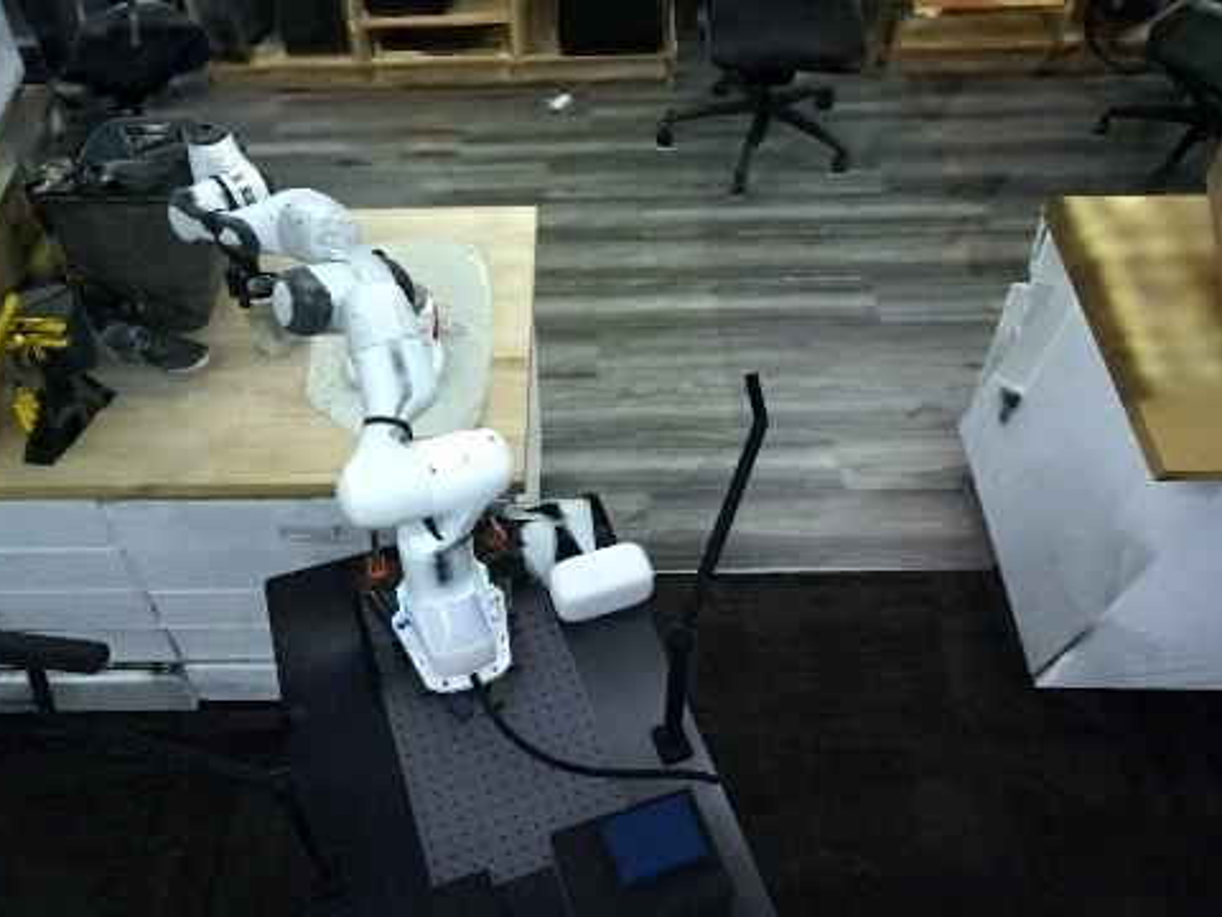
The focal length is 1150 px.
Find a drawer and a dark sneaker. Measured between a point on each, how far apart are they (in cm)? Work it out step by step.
Drawer: pixel (59, 569), depth ≈ 231.9 cm
Dark sneaker: pixel (151, 350), depth ≈ 227.0 cm
Offset across the image ≈ 48.0 cm
Depth offset = 231.9 - 227.0 = 4.9 cm
Total distance = √(offset across the image² + depth offset²) = √(48.0² + 4.9²) = 48.2 cm
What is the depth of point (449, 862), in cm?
165.4
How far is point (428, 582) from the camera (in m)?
1.737
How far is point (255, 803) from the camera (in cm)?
261.4
